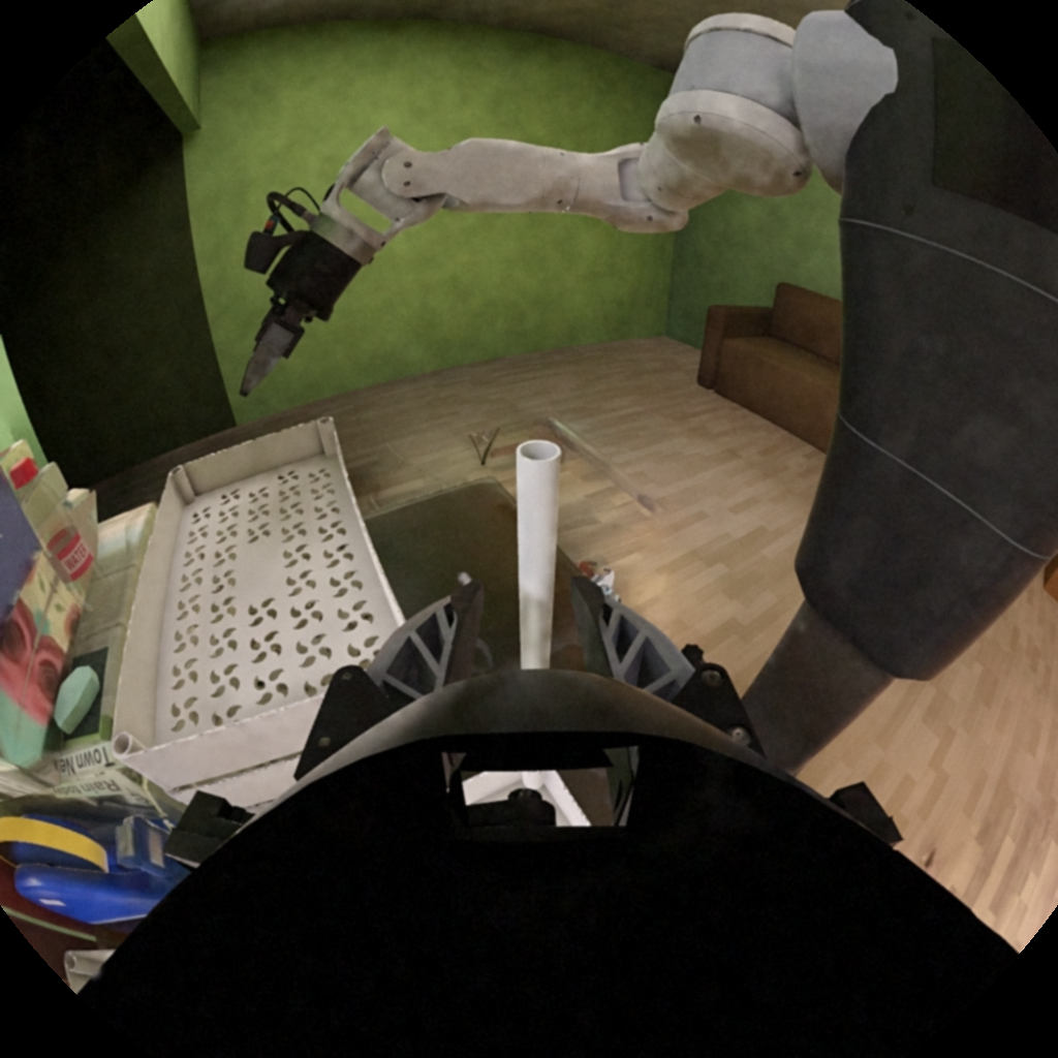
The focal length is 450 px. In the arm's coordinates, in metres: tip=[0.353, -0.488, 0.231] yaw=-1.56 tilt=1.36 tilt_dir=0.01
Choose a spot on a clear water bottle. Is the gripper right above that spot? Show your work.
Clear water bottle: at (37, 505)
Spot straight below the gripper: (528, 792)
Error right in the picture ≈ -0.377 m
Error up in the picture ≈ 0.057 m
Picture right, in the arm's axes = (cos(yaw), sin(yaw)) = (cos(-1.56), sin(-1.56)) = (0.011, -1.000)
Picture up, in the arm's axes = (-sin(yaw), cos(yaw)) = (1.000, 0.011)
Move = error right · picture right + error up · picture up = -0.377 · (0.011, -1.000) + 0.057 · (1.000, 0.011) = (0.053, 0.378) m
Goal = tip + move = (0.353, -0.488) + (0.053, 0.378) = (0.406, -0.110) m
Length of the move = √(0.053² + 0.378²) = 0.382 m
Lined up (within 0.02 m)? 0.382 ≥ 0.02, so no
